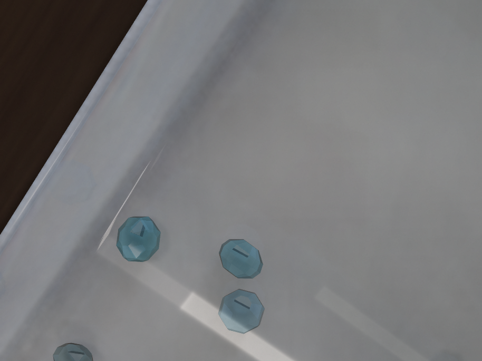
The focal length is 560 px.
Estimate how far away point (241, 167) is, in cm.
13.0
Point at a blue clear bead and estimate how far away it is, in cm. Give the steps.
Position in the image: (238, 313)
Endpoints: (230, 293), (252, 329)
Size in the image = √((252 - 230)² + (329 - 293)²) = 42 px
True size ≈ 1.0 cm
Depth = focal length × true size / size in the image = 560 × 1.0 / 42 = 13.3 cm
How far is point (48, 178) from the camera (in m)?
0.098
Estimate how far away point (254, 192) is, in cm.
13.2
